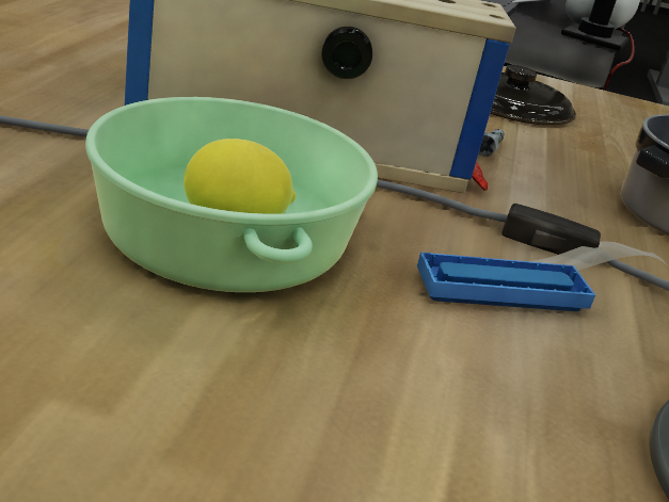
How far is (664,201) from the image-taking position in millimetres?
559

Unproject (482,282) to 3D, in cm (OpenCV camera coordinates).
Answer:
(8.2, 1.8, 43.6)

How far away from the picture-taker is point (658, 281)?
484 mm

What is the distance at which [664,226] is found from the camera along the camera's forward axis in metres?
0.563

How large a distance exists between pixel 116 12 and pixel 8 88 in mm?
264

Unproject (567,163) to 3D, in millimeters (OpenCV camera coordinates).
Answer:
(195, -73, 662)

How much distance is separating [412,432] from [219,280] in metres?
0.122

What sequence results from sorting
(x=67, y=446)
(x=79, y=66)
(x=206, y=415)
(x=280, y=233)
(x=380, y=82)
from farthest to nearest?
(x=79, y=66) → (x=380, y=82) → (x=280, y=233) → (x=206, y=415) → (x=67, y=446)

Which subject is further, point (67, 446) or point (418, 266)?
point (418, 266)

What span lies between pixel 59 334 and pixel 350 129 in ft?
0.876

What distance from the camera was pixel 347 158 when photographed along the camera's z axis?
1.539 ft

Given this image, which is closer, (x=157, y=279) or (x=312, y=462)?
(x=312, y=462)

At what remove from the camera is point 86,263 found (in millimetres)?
403

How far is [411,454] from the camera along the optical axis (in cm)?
32.4

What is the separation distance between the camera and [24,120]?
0.526 meters

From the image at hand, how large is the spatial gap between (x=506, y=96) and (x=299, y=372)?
47.0 cm

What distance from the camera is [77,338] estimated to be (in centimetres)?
35.0

